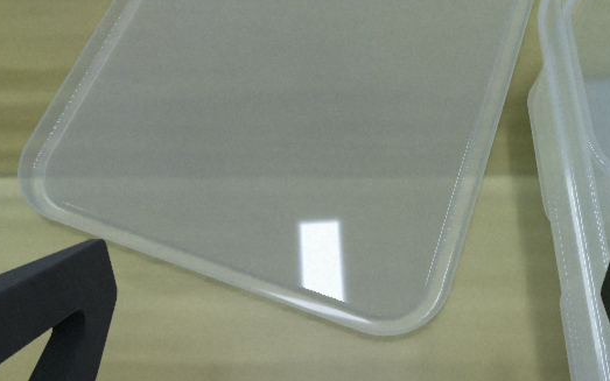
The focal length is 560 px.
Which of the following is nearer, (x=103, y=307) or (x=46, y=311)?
(x=46, y=311)

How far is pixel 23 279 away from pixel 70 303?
0.045 ft

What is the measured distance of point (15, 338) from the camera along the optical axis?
8.0 centimetres

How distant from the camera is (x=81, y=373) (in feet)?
0.324

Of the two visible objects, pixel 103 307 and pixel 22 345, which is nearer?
pixel 22 345

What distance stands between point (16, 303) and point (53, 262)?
1.2 cm

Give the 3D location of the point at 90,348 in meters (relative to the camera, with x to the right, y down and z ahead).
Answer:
(-0.039, 0.029, 0.102)

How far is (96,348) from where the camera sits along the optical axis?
10.5 cm

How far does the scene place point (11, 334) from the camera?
0.078 m

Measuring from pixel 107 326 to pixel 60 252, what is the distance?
21 mm

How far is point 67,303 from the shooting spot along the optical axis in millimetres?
93

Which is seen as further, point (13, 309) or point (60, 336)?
point (60, 336)

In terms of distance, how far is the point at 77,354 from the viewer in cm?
9.8

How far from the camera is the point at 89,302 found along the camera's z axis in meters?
0.102

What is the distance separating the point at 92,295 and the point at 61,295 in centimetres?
1.2

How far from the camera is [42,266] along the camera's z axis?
0.089m

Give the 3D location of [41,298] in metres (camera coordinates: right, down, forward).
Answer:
(-0.040, 0.017, 0.086)

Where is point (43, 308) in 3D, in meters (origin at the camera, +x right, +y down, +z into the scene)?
(-0.040, 0.018, 0.086)

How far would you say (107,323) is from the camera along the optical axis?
0.361 feet
